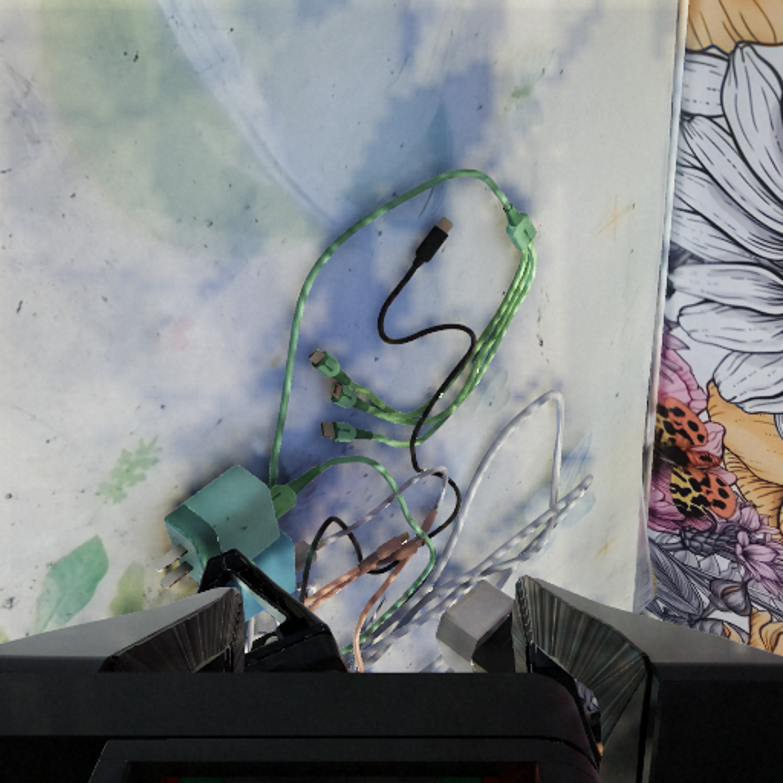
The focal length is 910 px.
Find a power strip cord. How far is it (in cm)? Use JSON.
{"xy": [375, 653], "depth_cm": 60.7}
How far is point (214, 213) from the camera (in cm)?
36.6
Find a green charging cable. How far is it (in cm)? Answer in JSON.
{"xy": [519, 224], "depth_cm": 49.2}
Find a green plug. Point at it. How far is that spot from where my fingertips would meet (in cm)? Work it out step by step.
Where the fingertips would meet: at (380, 616), depth: about 17.3 cm
Green plug: at (233, 506), depth: about 42.0 cm
Ahead = object depth - fingertip depth = 42.0 - 17.3 = 24.7 cm
Right of the fingertips: about -7.1 cm
Down from the fingertips: about 1.1 cm
Straight-line distance = sqrt(ahead^2 + right^2 + down^2) = sqrt(24.7^2 + (-7.1)^2 + 1.1^2) = 25.7 cm
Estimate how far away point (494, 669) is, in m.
0.34
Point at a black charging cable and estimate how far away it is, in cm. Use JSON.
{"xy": [436, 240], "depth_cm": 45.7}
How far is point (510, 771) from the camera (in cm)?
8.1
